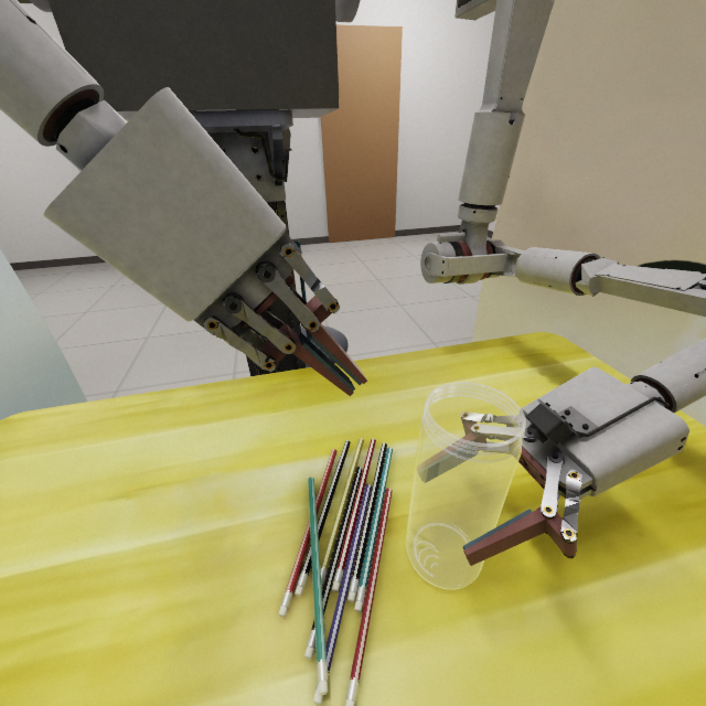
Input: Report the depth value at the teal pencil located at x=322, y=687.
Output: 0.239 meters
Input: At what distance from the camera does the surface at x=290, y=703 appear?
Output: 0.243 meters
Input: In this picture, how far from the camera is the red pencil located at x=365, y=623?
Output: 0.276 meters
